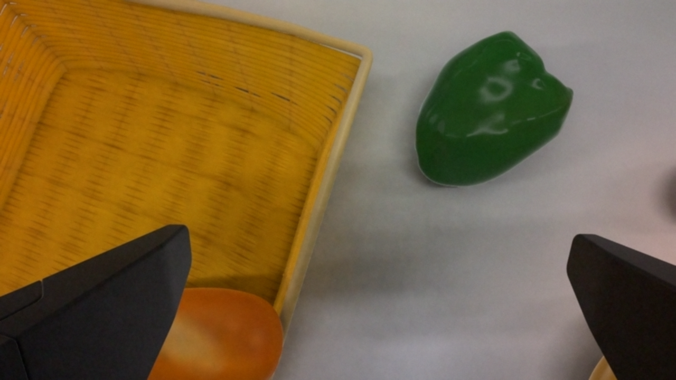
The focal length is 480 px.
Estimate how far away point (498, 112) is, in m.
0.265
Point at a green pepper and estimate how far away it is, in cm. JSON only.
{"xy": [472, 141], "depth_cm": 26.8}
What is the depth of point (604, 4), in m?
0.329
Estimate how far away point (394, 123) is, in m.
0.351
